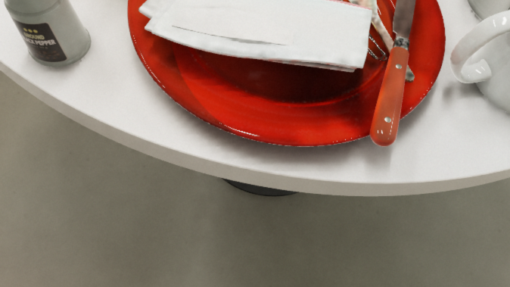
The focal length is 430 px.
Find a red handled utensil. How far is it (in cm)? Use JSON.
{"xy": [391, 88], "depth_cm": 31.1}
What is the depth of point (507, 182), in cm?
117.0
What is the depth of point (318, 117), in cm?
31.0
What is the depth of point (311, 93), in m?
0.339
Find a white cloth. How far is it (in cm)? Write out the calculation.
Pixel: (203, 22)
Edge pixels: (145, 1), (368, 43)
Size in pixels = sqrt((368 - 145)^2 + (43 - 1)^2) = 227 px
Real size: about 16.5 cm
Distance from the camera = focal length * real size / size in pixels = 430 * 16.5 / 227 = 31.3 cm
